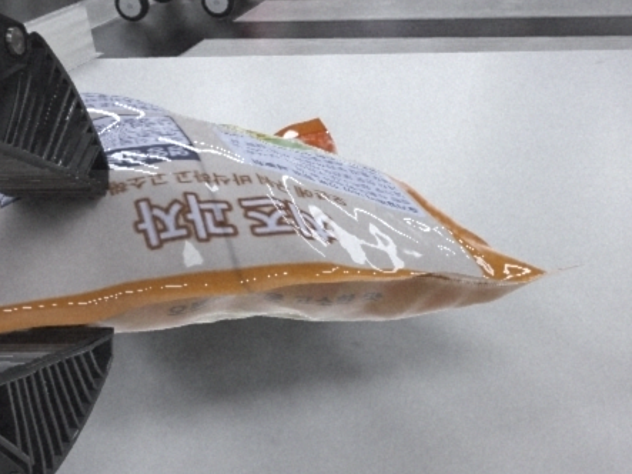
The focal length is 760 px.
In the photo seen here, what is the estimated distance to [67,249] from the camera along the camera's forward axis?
185mm

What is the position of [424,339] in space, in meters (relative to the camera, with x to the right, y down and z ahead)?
(0.039, 0.037, 0.273)

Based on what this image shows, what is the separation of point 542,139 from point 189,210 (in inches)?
11.46

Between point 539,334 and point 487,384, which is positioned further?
point 539,334

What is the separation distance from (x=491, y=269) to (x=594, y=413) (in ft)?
0.193

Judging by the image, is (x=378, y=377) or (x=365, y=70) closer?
(x=378, y=377)

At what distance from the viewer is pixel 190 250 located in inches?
7.38

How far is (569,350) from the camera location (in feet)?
0.853

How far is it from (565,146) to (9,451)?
347 mm

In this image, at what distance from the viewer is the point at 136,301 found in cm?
17.3

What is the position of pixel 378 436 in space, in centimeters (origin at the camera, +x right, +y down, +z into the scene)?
(1.9, 6.1, 23.2)

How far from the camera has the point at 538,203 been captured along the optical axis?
1.181 feet

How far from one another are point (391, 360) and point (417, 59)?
0.382m

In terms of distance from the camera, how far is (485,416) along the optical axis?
0.235m

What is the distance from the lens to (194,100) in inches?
21.65

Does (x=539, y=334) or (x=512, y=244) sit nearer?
(x=539, y=334)

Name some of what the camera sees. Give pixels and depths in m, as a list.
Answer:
- orange snack bag [355, 254]: 0.201 m

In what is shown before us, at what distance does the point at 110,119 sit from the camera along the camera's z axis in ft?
0.761
